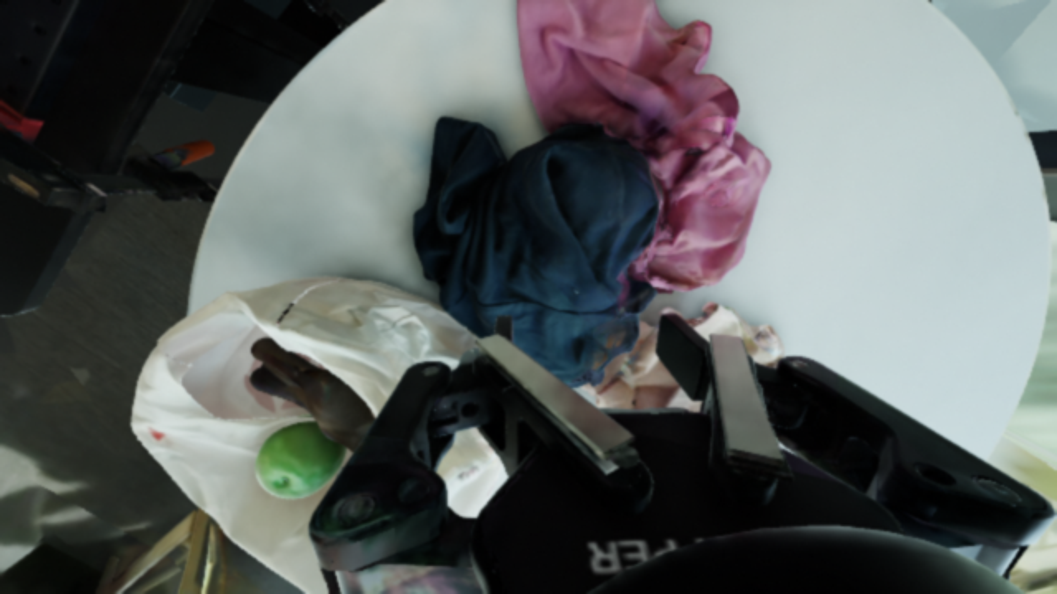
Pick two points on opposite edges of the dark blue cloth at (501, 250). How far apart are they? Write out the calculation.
True span: about 19.5 cm
Edges: (414, 247), (638, 257)
Span in the image = sqrt((638 - 414)^2 + (257 - 247)^2) = 224 px
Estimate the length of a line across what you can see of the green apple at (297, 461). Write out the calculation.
True span: about 7.6 cm
Edges: (269, 436), (325, 486)
Span in the image = sqrt((325 - 269)^2 + (486 - 436)^2) = 75 px
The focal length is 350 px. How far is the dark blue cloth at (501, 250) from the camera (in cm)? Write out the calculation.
Depth = focal length * true span / span in the image = 350 * 19.5 / 224 = 30.5 cm
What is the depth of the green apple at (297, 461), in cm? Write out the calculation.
Depth = focal length * true span / span in the image = 350 * 7.6 / 75 = 35.5 cm
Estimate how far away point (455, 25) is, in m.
0.289
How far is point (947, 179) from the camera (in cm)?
34.5
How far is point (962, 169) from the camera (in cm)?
34.2
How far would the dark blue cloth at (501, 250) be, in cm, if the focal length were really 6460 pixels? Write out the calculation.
Depth = focal length * true span / span in the image = 6460 * 19.5 / 224 = 562.4 cm
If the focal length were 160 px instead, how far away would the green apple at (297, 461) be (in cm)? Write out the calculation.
Depth = focal length * true span / span in the image = 160 * 7.6 / 75 = 16.2 cm
